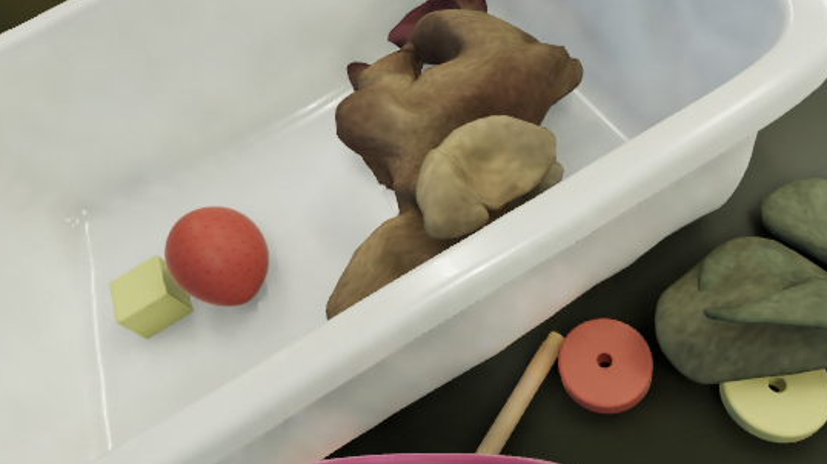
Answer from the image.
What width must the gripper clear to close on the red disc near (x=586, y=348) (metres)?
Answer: 0.037
